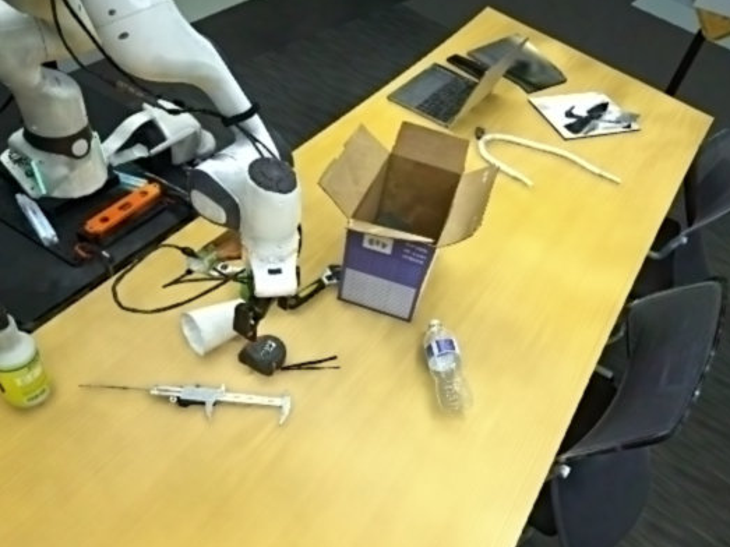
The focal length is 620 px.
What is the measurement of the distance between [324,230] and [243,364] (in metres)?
0.412

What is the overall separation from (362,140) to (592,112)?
110.0cm

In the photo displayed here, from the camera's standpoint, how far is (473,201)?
120.0cm

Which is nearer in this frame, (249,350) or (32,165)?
(249,350)

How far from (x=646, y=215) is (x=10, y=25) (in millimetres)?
1537

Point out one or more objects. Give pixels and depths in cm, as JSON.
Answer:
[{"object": "tape measure", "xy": [270, 355], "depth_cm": 117.9}, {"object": "white equipment", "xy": [165, 147], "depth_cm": 147.6}, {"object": "cardboard box", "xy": [422, 162], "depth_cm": 131.4}, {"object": "chair", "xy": [660, 330], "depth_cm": 129.4}, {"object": "white paper cup", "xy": [196, 327], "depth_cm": 122.4}, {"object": "silver caliper", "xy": [198, 398], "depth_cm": 112.1}]

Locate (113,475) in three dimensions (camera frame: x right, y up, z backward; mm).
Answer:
(-394, -319, -1027)

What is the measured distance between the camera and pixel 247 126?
3.260 ft

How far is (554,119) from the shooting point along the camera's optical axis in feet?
6.468

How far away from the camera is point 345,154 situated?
122.1 cm

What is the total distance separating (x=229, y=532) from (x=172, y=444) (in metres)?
0.182

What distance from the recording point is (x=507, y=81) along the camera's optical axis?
2113 millimetres

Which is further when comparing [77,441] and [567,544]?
[567,544]

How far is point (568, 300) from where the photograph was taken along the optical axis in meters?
1.429

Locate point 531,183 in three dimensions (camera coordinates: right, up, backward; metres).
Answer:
(0.464, 0.252, -1.699)

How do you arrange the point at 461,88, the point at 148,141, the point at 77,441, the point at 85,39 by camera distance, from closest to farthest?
the point at 77,441 → the point at 85,39 → the point at 148,141 → the point at 461,88

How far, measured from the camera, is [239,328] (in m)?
1.060

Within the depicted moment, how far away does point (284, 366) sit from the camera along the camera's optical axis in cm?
120.5
